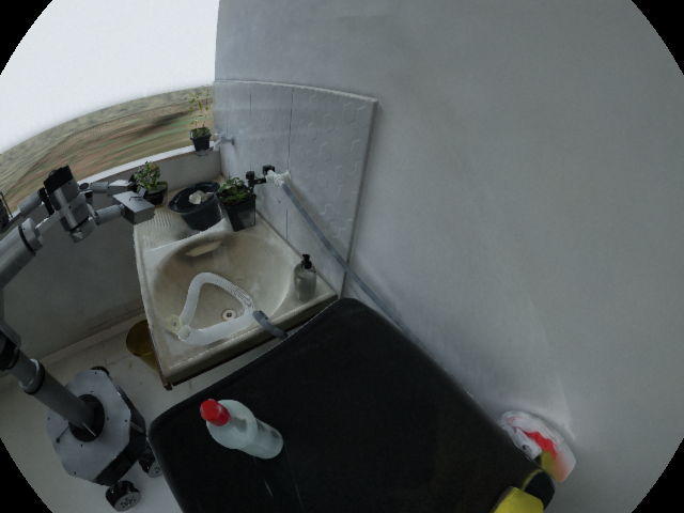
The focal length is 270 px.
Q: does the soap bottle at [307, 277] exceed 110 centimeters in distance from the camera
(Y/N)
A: N
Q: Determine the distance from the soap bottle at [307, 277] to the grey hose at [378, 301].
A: About 22.5 centimeters
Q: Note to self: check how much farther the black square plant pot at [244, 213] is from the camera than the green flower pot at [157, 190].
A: About 20.9 centimeters
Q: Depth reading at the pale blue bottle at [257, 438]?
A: About 27.0 centimeters
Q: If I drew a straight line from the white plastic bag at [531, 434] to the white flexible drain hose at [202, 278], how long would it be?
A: About 108.8 centimeters
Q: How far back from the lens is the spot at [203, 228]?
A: About 115.7 centimeters
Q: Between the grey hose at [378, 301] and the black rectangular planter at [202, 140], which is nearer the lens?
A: The grey hose
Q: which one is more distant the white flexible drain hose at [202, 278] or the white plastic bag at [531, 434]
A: The white flexible drain hose
